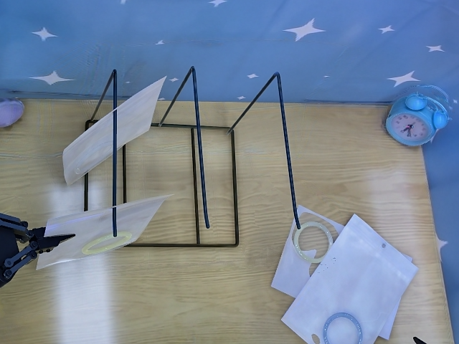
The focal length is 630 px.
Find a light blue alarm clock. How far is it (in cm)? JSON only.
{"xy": [413, 112], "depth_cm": 116.9}
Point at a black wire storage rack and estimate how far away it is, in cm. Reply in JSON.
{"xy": [204, 245], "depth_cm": 107.0}
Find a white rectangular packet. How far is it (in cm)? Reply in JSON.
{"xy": [135, 213], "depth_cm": 84.9}
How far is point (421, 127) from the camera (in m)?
1.196
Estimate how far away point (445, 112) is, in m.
1.153
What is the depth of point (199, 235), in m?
1.073
